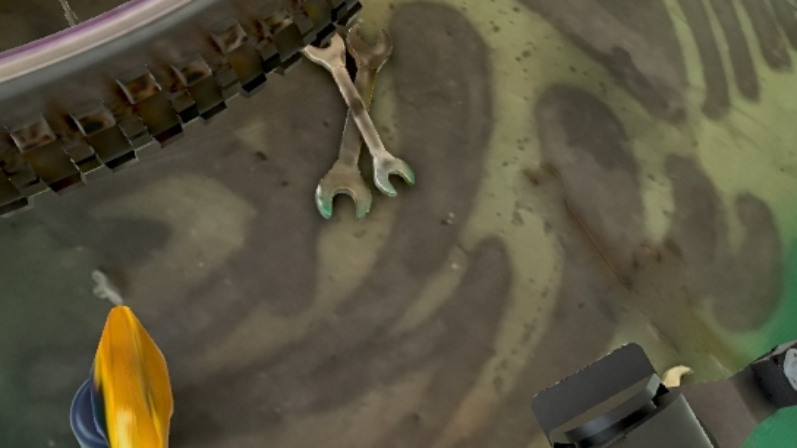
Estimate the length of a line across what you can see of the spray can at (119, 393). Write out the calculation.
Physical size ≈ 3.4 cm
Opposite edges: (87, 380), (171, 415)
Apparent size = sqrt((171 - 87)^2 + (415 - 380)^2) = 91 px
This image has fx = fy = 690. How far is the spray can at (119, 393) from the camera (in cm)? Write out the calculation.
Distance = focal length * physical size / apparent size = 690 * 3.4 / 91 = 25.8 cm
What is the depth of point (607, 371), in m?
0.353
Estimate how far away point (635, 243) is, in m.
0.534
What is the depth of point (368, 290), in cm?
43.3
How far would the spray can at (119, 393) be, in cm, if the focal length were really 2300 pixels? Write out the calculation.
Distance = focal length * physical size / apparent size = 2300 * 3.4 / 91 = 85.9 cm
